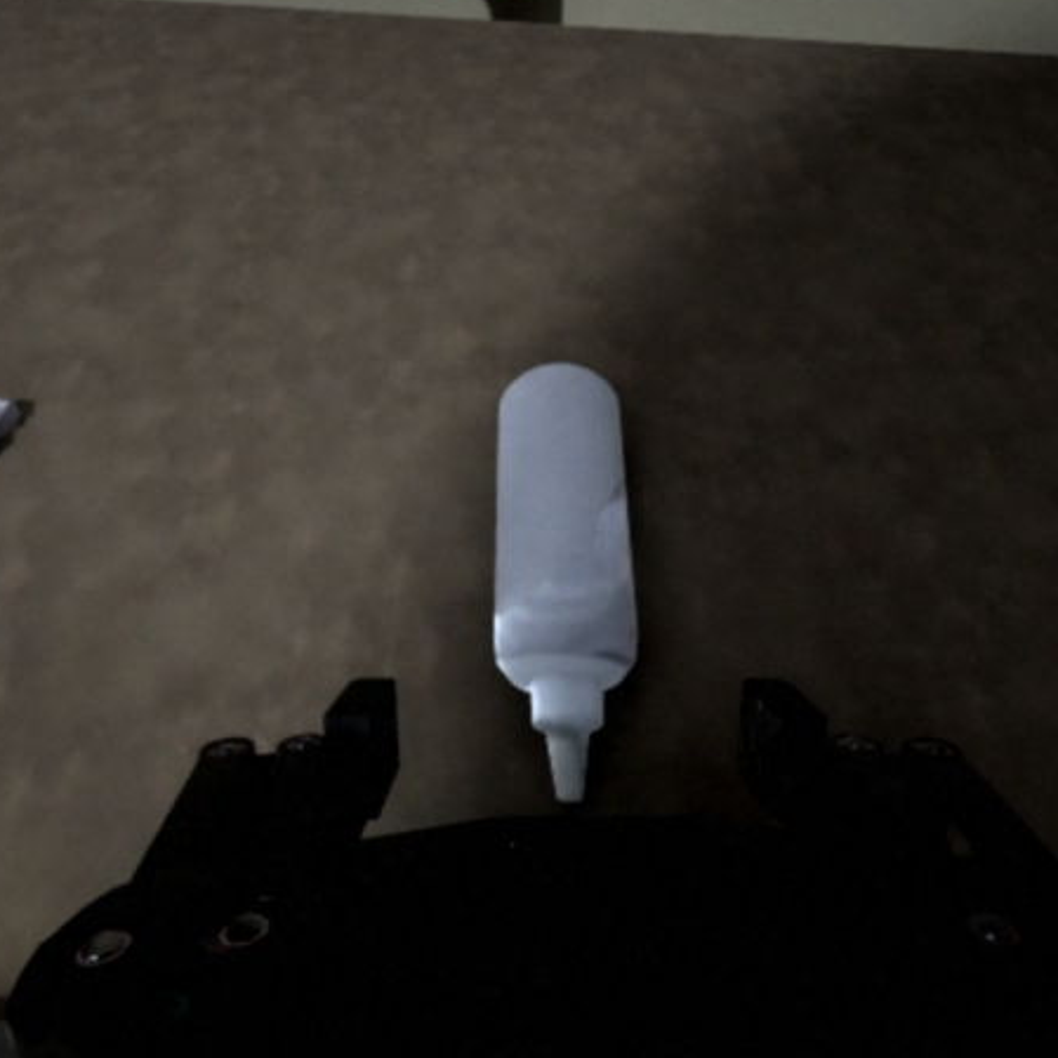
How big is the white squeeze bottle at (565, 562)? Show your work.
Actual size ≈ 12.7 cm
Edge pixels: (565, 363), (565, 801)
Apparent size = 801 - 363 = 438 px
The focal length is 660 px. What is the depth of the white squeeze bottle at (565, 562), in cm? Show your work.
Distance = focal length · actual size / apparent size = 660 · 12.7 / 438 = 19.1 cm
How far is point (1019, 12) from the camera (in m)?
0.394
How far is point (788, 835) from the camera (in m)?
0.065
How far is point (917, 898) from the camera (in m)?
0.056
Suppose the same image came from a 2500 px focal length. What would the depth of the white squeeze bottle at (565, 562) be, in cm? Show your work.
Distance = focal length · actual size / apparent size = 2500 · 12.7 / 438 = 72.5 cm
